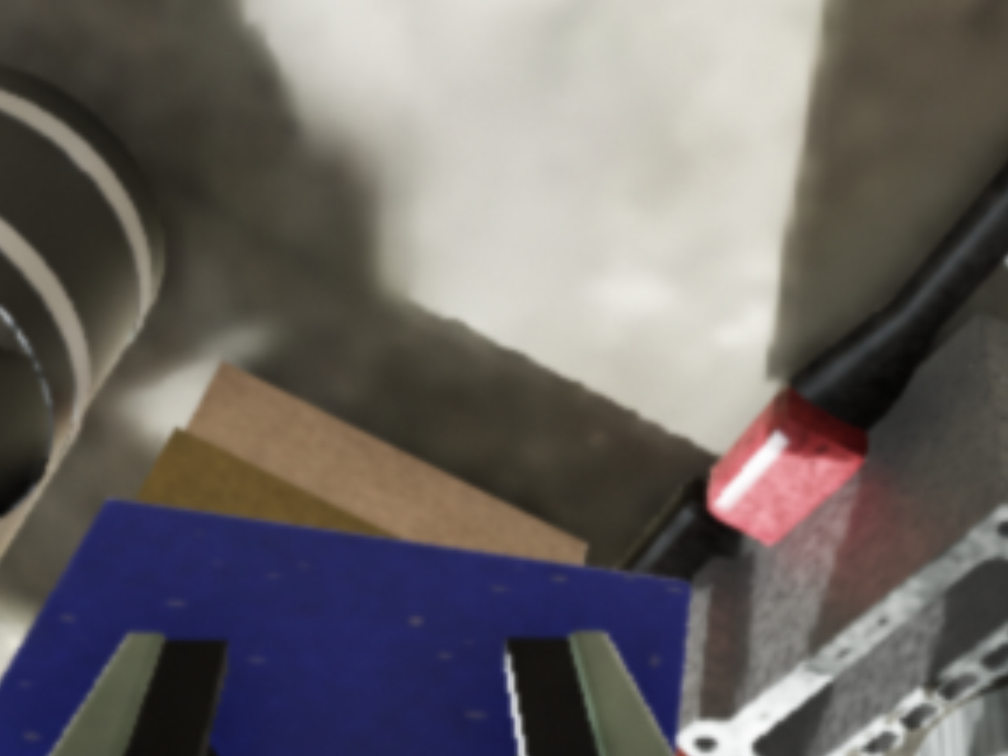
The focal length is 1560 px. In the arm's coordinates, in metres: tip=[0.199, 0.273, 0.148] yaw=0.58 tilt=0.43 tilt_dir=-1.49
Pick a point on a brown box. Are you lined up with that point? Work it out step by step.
Brown box: at (246, 407)
Going straight down, the gripper lands at: (587, 15)
Gap right in the picture ≈ -0.082 m
Gap up in the picture ≈ -0.115 m
Picture right, in the arm's axes = (cos(yaw), sin(yaw)) = (cos(0.58), sin(0.58)) = (0.836, 0.548)
Picture up, in the arm's axes = (-sin(yaw), cos(yaw)) = (-0.548, 0.836)
Move = gap right × picture right + gap up × picture up = -0.082 × (0.836, 0.548) + (-0.115) × (-0.548, 0.836) = (-0.006, -0.141) m
Target = tip + move = (0.199, 0.273) + (-0.006, -0.141) = (0.193, 0.132) m
Length of the move = √((-0.006)² + (-0.141)²) = 0.141 m
Lined up (within 0.02 m)? 0.141 ≥ 0.02, so no
